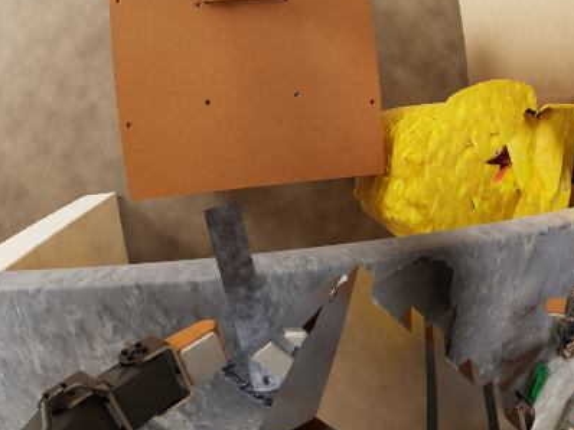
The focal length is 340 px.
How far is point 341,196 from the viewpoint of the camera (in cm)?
111.6

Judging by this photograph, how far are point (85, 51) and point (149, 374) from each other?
1072 mm

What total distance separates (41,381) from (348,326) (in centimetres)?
35.1

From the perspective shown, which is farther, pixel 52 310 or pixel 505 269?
pixel 505 269

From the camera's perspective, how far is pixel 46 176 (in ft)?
3.04

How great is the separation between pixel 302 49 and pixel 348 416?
2.407 feet

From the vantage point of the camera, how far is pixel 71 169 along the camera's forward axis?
3.080 feet

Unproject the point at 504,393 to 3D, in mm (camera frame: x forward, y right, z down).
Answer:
(383, 319, 251)

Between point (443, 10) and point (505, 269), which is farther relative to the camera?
point (443, 10)

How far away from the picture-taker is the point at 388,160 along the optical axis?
799mm

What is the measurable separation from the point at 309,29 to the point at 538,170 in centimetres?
56.3

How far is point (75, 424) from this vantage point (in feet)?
0.34

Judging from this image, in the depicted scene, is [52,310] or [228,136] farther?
[228,136]

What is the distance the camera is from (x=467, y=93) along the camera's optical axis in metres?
0.60

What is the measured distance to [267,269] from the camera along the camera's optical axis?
0.899ft

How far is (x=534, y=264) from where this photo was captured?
32.8cm

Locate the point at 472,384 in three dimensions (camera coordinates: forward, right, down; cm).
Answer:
(10.0, 6.7, 5.9)
